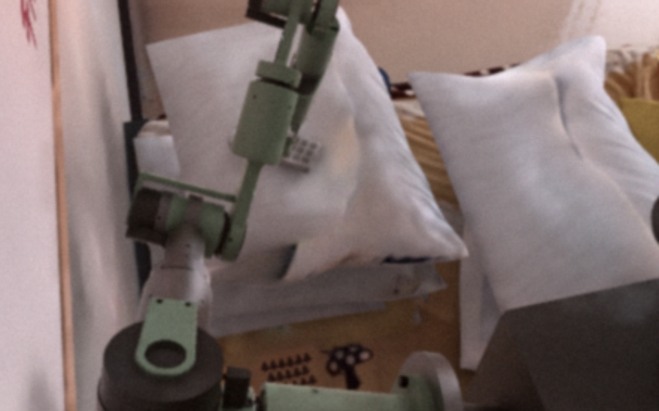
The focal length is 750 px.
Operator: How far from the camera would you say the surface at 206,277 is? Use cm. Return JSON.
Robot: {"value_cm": 81}
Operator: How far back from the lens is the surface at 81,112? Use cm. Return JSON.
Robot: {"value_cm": 116}
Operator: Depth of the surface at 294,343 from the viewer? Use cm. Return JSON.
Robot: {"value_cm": 151}
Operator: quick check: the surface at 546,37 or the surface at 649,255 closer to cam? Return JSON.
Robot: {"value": "surface at 649,255"}
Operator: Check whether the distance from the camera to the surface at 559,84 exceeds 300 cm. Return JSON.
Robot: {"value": false}
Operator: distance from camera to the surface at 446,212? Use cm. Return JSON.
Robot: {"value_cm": 174}
